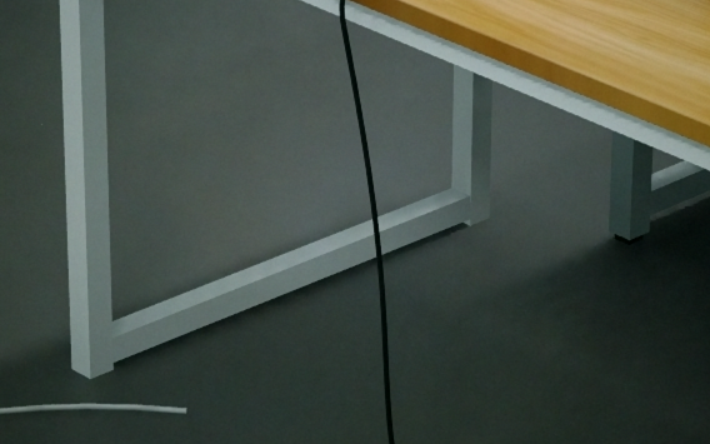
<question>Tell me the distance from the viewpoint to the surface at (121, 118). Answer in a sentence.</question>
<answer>The surface at (121, 118) has a depth from the camera of 18.7 ft.</answer>
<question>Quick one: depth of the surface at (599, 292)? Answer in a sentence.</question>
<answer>The z-distance from the camera to the surface at (599, 292) is 16.9 ft.</answer>
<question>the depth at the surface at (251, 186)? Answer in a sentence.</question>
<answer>The surface at (251, 186) appears at a camera distance of 17.9 ft.</answer>
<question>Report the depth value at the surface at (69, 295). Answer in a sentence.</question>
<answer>The distance from the camera to the surface at (69, 295) comes out to 16.9 ft.</answer>
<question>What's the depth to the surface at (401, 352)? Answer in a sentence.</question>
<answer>Seen from the camera, the surface at (401, 352) lies at a depth of 16.4 ft.</answer>
